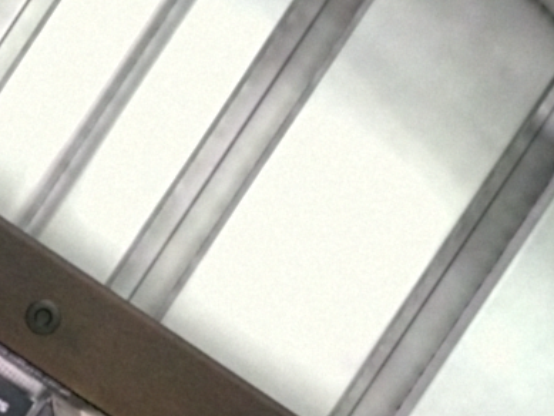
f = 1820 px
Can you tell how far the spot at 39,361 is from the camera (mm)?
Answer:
255
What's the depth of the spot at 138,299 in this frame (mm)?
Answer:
290
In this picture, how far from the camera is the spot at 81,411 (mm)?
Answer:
254
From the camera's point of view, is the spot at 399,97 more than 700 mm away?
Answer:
no
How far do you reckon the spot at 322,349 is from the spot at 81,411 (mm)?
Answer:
44
